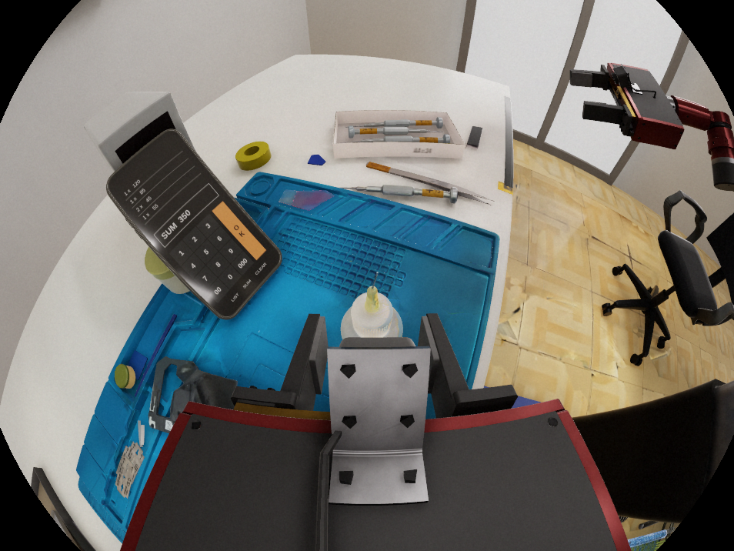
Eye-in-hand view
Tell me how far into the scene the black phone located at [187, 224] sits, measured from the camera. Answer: about 7.2 inches
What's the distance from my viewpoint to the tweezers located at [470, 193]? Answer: about 11.1 inches
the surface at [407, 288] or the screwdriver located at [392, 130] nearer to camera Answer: the surface at [407, 288]
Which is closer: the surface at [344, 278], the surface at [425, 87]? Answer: the surface at [344, 278]
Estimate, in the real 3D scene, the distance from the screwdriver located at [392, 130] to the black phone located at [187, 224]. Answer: about 11.3 inches
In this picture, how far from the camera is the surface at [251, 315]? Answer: about 8.6 inches
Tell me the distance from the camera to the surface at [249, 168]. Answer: about 12.5 inches
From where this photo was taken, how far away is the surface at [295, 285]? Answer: about 9.1 inches
